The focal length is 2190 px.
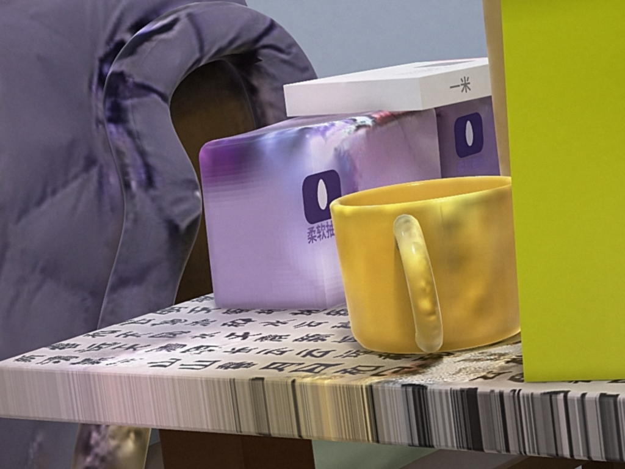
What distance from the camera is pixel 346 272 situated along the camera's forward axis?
1079mm

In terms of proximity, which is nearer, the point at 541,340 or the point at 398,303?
the point at 541,340

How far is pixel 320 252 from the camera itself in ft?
3.963

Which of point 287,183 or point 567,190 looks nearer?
point 567,190

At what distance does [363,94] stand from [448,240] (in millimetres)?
240

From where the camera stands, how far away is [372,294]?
1.063m

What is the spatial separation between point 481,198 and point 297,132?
183 mm

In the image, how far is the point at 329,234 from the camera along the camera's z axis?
1.209 m

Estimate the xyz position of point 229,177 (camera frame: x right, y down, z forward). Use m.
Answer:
(-0.047, -0.032, 1.234)

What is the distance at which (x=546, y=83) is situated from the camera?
3.143ft

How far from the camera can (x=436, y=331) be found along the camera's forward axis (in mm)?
1022

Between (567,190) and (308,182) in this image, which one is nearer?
(567,190)

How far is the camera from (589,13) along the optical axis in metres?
0.947

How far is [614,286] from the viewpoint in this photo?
95.2 centimetres

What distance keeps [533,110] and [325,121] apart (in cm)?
30.8

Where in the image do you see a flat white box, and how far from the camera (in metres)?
(395,90), 1.252 metres

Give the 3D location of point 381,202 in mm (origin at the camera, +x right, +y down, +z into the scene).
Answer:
(35, -16, 1126)

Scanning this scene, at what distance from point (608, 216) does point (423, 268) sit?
0.098m
